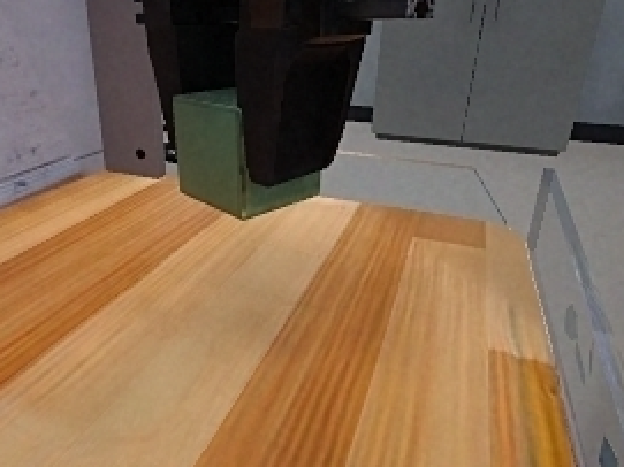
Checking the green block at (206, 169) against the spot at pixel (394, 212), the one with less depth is the green block at (206, 169).
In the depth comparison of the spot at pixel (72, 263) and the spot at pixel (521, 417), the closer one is the spot at pixel (521, 417).
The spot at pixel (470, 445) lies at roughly 12.3 cm from the camera.
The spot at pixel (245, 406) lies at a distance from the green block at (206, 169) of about 6.3 cm.
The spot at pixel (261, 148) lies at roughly 10.7 cm from the camera.
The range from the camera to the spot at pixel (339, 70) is 11.6 cm.
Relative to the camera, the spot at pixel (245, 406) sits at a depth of 12.6 cm.
